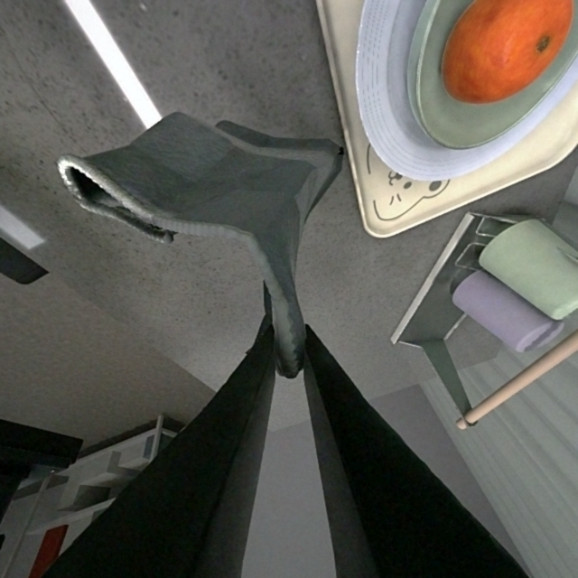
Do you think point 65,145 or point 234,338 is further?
point 234,338

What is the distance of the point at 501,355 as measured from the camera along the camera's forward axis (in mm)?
746

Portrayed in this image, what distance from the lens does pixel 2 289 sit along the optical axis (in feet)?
3.88

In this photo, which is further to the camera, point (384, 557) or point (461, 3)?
point (461, 3)

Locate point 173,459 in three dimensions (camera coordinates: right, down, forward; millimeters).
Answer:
(-19, 28, 42)

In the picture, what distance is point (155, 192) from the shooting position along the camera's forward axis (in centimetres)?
9.8

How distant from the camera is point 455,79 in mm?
209

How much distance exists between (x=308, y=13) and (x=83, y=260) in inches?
13.61

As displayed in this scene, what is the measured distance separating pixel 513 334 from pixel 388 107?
0.34 metres

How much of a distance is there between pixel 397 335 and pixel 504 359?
465mm

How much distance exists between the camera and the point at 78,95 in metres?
0.21

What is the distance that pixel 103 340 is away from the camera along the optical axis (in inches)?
59.65

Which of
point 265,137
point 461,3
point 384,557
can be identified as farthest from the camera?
point 461,3

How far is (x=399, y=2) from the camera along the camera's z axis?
187 mm

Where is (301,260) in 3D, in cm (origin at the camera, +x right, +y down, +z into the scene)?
(1.8, -4.2, 37.1)

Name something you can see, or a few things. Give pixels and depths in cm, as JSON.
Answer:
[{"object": "dark grey cloth", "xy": [191, 197], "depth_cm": 10.1}, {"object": "light green cup", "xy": [531, 277], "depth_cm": 31.5}, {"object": "orange", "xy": [500, 61], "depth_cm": 18.2}, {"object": "grey-green cup rack", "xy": [460, 253], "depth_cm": 40.3}]

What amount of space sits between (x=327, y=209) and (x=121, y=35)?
23.9 centimetres

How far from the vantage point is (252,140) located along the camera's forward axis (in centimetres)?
15.9
